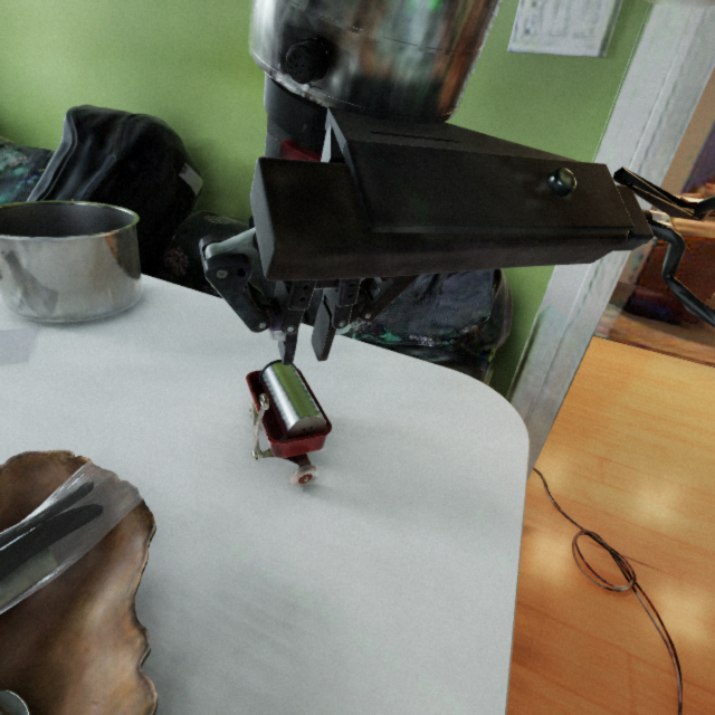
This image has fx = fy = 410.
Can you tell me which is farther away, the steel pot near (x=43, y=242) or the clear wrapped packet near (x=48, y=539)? The steel pot
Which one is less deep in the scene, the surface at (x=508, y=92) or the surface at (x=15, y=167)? The surface at (x=508, y=92)
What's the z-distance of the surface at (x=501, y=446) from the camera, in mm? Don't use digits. Three hundred eighty-three millimetres
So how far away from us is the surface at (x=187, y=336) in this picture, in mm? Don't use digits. Four hundred ninety millimetres
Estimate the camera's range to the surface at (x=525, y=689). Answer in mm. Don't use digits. Eight hundred thirty-five millimetres
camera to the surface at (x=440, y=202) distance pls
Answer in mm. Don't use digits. One hundred twenty millimetres
